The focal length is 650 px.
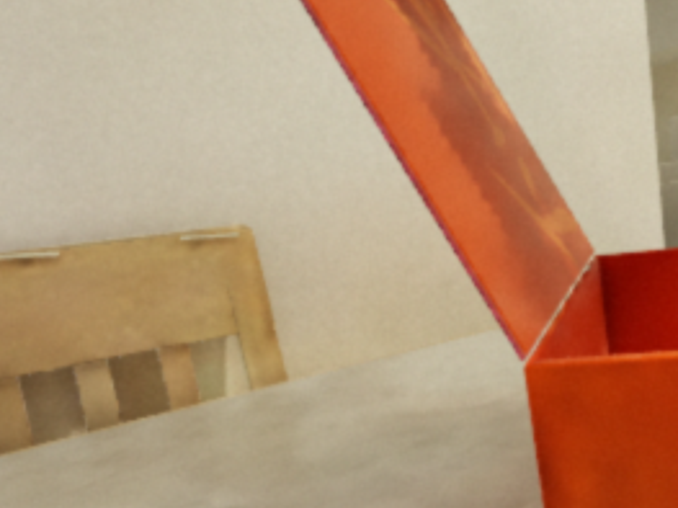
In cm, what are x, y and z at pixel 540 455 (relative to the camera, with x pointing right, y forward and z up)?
(5.1, 15.6, -5.2)

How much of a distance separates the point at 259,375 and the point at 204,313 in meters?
0.07

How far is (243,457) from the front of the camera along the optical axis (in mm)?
417

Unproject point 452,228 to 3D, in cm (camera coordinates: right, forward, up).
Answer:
(2.9, 16.1, 0.6)

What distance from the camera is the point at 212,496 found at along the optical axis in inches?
14.44

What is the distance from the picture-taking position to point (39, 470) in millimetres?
474

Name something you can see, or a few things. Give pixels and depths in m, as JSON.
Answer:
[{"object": "wooden chair", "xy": [81, 321], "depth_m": 0.610}]

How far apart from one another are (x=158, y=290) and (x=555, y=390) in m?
0.51

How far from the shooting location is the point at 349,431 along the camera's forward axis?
1.387ft

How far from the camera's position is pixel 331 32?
16.8 cm

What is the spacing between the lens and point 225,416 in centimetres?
51.5

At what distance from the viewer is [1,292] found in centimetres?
60.5

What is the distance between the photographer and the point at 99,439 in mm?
520
